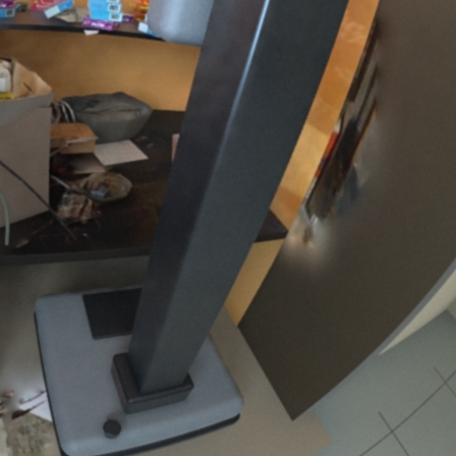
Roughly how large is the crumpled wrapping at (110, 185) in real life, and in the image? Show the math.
Actual size ≈ 12.6 cm
Opposite edges: (82, 190), (130, 182)
Apparent size = sqrt((130 - 82)^2 + (190 - 182)^2) = 49 px
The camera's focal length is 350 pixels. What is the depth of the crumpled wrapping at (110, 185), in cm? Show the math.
Distance = focal length * actual size / apparent size = 350 * 12.6 / 49 = 90.0 cm
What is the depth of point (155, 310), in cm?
53.6
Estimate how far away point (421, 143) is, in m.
0.589
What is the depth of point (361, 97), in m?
0.720
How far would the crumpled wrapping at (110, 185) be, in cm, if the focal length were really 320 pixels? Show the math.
Distance = focal length * actual size / apparent size = 320 * 12.6 / 49 = 82.3 cm
